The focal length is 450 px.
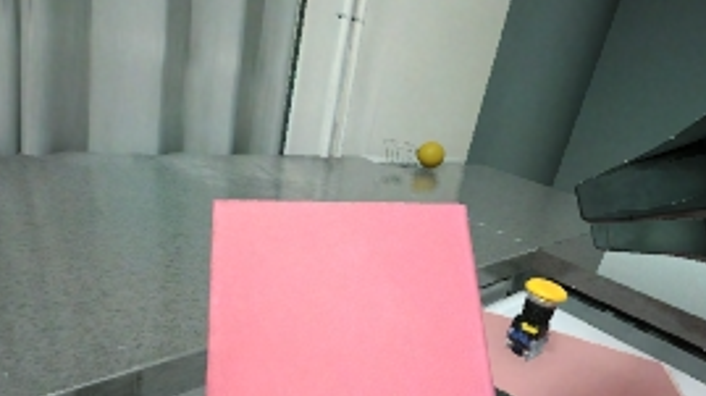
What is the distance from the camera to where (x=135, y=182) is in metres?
0.742

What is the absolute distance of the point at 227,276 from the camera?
94 millimetres

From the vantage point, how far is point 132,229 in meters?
0.567

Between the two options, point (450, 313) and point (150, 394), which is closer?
point (450, 313)

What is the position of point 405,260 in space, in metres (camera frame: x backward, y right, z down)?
(-0.103, 0.012, 0.015)

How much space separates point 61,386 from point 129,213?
0.346 metres

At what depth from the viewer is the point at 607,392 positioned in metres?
0.400

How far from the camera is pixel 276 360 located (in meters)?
0.088

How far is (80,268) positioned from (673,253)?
1.689ft

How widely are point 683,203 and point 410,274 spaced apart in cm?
17.3

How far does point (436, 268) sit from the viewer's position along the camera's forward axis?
104mm

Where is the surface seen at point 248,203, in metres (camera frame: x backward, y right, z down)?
(-0.102, -0.024, 0.002)

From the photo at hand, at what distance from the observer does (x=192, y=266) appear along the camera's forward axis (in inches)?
19.80

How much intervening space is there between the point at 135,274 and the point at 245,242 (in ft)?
1.398

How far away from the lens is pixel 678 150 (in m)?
0.218

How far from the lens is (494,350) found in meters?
0.434

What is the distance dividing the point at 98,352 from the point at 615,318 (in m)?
0.740

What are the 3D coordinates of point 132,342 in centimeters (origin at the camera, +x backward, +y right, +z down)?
(-35.9, -18.2, 12.1)

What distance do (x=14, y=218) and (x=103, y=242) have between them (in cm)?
11.9
